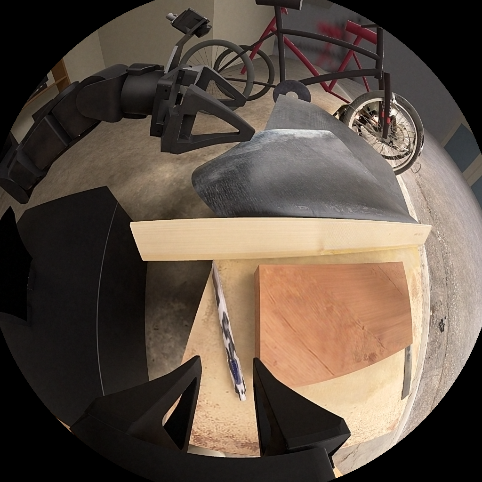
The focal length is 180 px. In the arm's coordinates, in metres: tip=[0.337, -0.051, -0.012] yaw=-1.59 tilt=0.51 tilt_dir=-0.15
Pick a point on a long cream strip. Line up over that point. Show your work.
Long cream strip: pixel (254, 242)
Going straight down, the gripper lands at: (227, 352)
Offset right in the image ~ 0.024 m
Offset up in the image ~ 0.101 m
Image right, in the arm's axes = (cos(yaw), sin(yaw)) = (cos(-1.59), sin(-1.59)) = (-0.019, -1.000)
Image up, in the arm's axes = (-sin(yaw), cos(yaw)) = (1.000, -0.019)
Move = offset right * image right + offset up * image up = 0.024 * (-0.019, -1.000) + 0.101 * (1.000, -0.019) = (0.101, -0.026) m
Target = tip + move = (0.337, -0.051) + (0.101, -0.026) = (0.438, -0.077) m
Length of the move = sqrt(0.101**2 + (-0.026)**2) = 0.104 m
Already lined up (within 0.02 m)? 0.104 >= 0.02, so no
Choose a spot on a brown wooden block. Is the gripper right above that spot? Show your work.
Brown wooden block: pixel (301, 322)
Going straight down, the gripper lands at: (227, 352)
Offset right in the image ~ 0.060 m
Offset up in the image ~ 0.026 m
Image right, in the arm's axes = (cos(yaw), sin(yaw)) = (cos(-1.59), sin(-1.59)) = (-0.019, -1.000)
Image up, in the arm's axes = (-sin(yaw), cos(yaw)) = (1.000, -0.019)
Move = offset right * image right + offset up * image up = 0.060 * (-0.019, -1.000) + 0.026 * (1.000, -0.019) = (0.025, -0.060) m
Target = tip + move = (0.337, -0.051) + (0.025, -0.060) = (0.362, -0.111) m
Length of the move = sqrt(0.025**2 + (-0.060)**2) = 0.065 m
Lined up (within 0.02 m)? 0.065 >= 0.02, so no
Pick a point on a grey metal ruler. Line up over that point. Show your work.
Grey metal ruler: pixel (408, 348)
Going straight down, the gripper lands at: (227, 352)
Offset right in the image ~ 0.251 m
Offset up in the image ~ -0.050 m (as if seen from straight overhead; perspective puts the point's pixel above the landing spot)
Image right, in the arm's axes = (cos(yaw), sin(yaw)) = (cos(-1.59), sin(-1.59)) = (-0.019, -1.000)
Image up, in the arm's axes = (-sin(yaw), cos(yaw)) = (1.000, -0.019)
Move = offset right * image right + offset up * image up = 0.251 * (-0.019, -1.000) + (-0.050) * (1.000, -0.019) = (-0.055, -0.250) m
Target = tip + move = (0.337, -0.051) + (-0.055, -0.250) = (0.282, -0.301) m
Length of the move = sqrt((-0.055)**2 + (-0.250)**2) = 0.256 m
Already lined up (within 0.02 m)? 0.256 >= 0.02, so no
